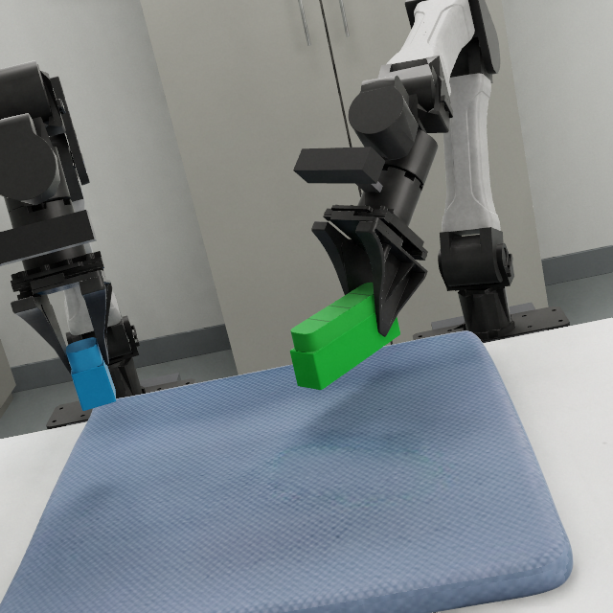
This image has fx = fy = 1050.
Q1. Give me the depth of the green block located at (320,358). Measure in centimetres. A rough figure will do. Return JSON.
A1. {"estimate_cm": 100}

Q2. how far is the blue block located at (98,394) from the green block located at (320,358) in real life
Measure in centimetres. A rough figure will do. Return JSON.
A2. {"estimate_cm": 21}

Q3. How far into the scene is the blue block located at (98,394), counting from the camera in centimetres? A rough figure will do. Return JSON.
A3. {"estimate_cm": 98}

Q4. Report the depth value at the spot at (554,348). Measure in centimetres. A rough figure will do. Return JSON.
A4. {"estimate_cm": 112}

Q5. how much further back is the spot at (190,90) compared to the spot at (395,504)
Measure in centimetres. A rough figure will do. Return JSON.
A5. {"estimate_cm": 189}

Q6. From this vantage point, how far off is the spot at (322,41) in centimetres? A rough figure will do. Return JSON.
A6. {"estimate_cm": 269}

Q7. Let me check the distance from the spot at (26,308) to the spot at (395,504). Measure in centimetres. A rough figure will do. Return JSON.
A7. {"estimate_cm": 35}

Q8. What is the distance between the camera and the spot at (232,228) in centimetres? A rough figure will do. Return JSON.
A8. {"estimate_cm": 286}

